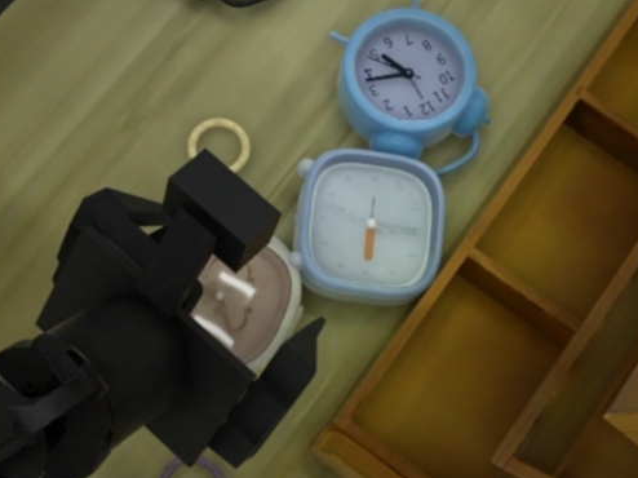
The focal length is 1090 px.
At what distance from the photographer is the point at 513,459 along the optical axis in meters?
0.46

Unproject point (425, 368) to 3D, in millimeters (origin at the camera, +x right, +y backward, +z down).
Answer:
(66, -674, 80)

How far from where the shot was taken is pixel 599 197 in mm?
717

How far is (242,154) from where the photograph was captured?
0.70 metres

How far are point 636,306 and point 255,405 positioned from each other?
18.0 centimetres

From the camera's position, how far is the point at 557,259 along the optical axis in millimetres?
702

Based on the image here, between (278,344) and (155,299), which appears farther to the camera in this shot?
(278,344)

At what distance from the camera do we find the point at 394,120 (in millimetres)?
683

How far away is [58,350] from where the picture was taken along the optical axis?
421 mm

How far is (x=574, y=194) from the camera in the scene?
0.72m

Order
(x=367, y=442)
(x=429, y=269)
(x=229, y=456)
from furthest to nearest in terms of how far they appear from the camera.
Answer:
1. (x=429, y=269)
2. (x=367, y=442)
3. (x=229, y=456)

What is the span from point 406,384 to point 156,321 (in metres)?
0.24

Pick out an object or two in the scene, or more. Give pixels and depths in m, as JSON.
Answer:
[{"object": "light blue round alarm clock", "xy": [384, 61], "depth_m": 0.696}, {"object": "beige ring", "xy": [244, 136], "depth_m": 0.708}, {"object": "light blue square alarm clock", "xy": [385, 234], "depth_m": 0.667}]

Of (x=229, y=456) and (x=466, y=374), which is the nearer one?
(x=229, y=456)

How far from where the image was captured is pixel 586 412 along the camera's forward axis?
49.7 cm

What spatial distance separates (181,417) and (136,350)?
54mm

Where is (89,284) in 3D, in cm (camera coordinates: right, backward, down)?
(-10.4, -49.6, 2.1)

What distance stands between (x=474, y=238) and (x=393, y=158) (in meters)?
0.07
